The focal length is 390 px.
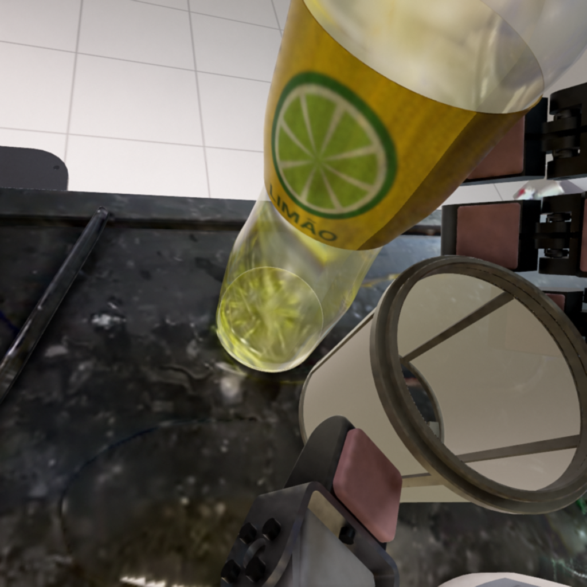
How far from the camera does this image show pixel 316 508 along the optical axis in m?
0.095

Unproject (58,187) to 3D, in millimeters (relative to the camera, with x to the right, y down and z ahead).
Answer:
(-503, -228, 845)

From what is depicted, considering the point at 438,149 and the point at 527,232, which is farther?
the point at 527,232

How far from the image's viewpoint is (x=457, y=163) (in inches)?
3.57

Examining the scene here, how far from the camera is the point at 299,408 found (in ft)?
0.605

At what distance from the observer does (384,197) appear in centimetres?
9.8

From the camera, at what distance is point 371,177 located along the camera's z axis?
9.3cm

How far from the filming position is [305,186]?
0.343ft

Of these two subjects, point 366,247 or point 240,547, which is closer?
point 240,547

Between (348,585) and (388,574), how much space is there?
0.058 ft

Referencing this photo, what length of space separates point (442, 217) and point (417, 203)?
63 mm

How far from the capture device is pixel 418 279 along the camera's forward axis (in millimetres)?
123

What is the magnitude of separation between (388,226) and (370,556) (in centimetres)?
8.5

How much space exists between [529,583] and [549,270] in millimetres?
139

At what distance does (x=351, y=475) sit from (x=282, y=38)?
10.8 centimetres

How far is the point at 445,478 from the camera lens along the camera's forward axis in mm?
100

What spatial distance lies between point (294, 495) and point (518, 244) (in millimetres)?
115

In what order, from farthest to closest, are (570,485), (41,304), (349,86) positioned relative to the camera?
(41,304), (570,485), (349,86)

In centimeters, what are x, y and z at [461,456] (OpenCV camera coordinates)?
(7.4, 7.1, 17.3)

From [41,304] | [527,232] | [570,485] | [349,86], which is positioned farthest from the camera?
[41,304]

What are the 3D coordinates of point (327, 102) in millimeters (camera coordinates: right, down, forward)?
(7, -41, 84)

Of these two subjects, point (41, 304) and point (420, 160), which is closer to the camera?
point (420, 160)

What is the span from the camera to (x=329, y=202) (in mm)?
105
